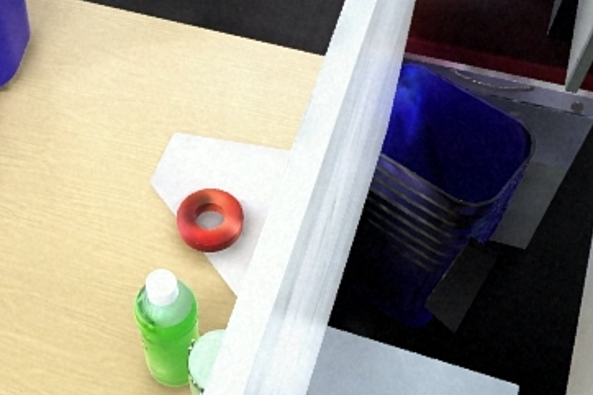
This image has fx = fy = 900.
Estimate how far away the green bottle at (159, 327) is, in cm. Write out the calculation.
Actual size ≈ 6.2 cm
Edge pixels: (138, 329), (197, 326)
Apparent size = √((197 − 138)² + (329 − 326)²) = 59 px
Distance = focal length × actual size ÷ apparent size = 900 × 6.2 ÷ 59 = 94.6 cm
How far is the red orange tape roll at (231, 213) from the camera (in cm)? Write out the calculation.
Actual size ≈ 8.5 cm
Edge pixels: (176, 220), (244, 220)
Apparent size = 244 − 176 = 68 px
Distance = focal length × actual size ÷ apparent size = 900 × 8.5 ÷ 68 = 112.5 cm
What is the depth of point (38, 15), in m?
1.346
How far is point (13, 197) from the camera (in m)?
1.193
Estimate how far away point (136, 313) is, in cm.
92.3
